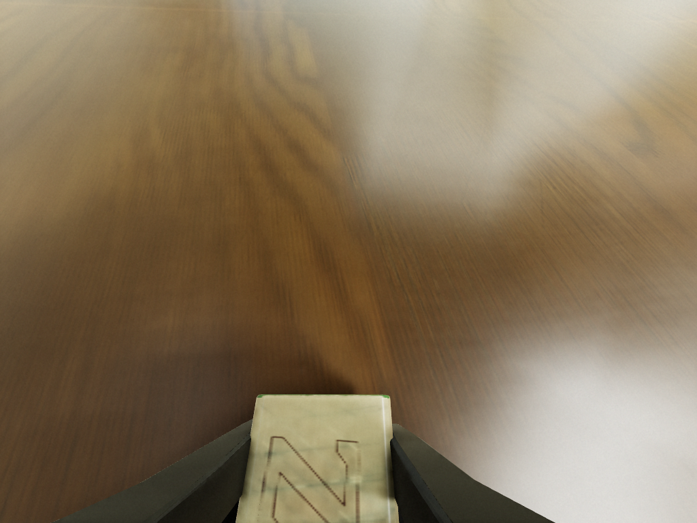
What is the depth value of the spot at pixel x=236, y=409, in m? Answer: Maybe 0.088 meters.
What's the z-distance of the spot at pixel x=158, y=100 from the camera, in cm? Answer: About 18.3 centimeters.
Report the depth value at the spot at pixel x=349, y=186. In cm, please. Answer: I'd estimate 14.1 centimeters.
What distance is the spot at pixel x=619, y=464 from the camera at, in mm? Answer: Roughly 81 millimeters.
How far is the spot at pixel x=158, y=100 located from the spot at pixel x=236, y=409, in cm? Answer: Estimated: 21.8 centimeters.
